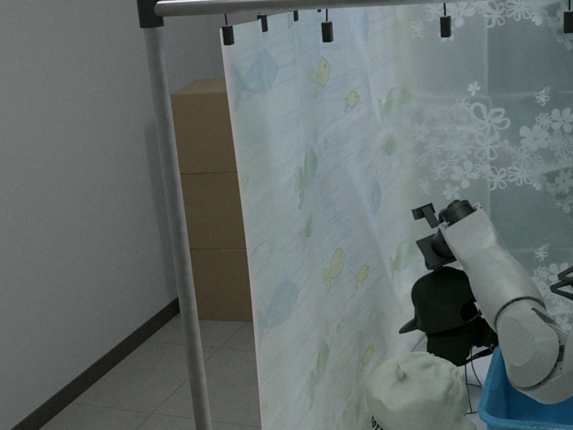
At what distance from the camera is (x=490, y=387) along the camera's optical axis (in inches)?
67.95

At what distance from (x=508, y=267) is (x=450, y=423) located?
0.303m

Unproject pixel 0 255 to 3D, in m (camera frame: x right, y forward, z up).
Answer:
(-1.051, 3.375, -0.148)

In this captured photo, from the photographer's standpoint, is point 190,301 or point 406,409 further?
point 406,409

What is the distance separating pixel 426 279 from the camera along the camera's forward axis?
1.964m

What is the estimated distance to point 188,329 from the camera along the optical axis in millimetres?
1311

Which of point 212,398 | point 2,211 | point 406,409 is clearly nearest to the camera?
point 406,409

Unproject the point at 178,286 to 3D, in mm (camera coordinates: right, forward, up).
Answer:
(-153, 1295, -102)

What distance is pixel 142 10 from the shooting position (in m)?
1.177

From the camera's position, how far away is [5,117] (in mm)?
3373

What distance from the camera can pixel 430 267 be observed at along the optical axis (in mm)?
1884

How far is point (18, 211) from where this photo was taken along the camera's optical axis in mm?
3456

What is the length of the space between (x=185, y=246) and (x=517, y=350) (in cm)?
55.4

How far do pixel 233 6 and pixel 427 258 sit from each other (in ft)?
2.973

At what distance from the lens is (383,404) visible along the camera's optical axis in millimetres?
1585

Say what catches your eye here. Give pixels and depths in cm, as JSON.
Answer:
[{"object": "black cap", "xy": [445, 292], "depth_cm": 193.3}, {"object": "pale cap", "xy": [413, 377], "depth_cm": 160.9}]

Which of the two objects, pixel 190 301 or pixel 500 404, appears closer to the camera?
pixel 190 301

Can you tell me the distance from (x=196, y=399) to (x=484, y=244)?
623 mm
